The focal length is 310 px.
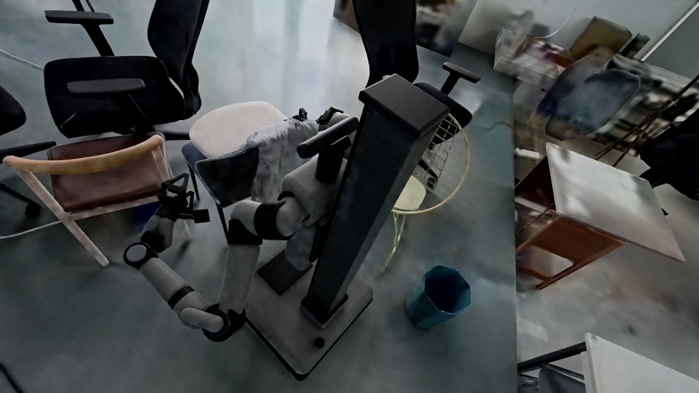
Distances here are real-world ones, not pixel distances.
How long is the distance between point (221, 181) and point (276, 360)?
0.81m

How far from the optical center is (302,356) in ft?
3.89

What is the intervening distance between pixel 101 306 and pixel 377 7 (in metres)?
2.06

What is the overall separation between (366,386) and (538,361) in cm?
82.6

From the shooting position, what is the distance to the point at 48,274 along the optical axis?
4.425 ft

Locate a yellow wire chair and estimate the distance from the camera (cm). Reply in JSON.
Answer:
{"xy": [411, 205], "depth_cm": 144.2}

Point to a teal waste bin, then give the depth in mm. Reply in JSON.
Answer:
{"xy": [433, 310], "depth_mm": 1358}

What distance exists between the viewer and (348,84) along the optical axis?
9.056ft

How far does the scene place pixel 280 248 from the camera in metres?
1.45

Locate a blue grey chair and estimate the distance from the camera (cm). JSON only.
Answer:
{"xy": [227, 189], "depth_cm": 112.6}

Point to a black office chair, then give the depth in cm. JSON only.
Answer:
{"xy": [173, 24], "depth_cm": 150.6}

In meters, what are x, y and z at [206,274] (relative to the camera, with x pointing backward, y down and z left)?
(-1.493, 0.375, 0.686)

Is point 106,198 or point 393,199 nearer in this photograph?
point 393,199

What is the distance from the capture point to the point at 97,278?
138.0cm

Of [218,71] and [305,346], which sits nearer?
[305,346]

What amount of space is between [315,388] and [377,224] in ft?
3.11

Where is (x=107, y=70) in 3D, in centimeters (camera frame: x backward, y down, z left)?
(-152.7, -61.8, 118.7)

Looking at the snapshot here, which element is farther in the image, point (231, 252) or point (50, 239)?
point (50, 239)

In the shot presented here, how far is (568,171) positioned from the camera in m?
2.00

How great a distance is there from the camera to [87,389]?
45.19 inches

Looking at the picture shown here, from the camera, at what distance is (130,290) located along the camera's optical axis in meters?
1.38

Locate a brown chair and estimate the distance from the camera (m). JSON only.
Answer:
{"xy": [85, 177], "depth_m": 1.182}
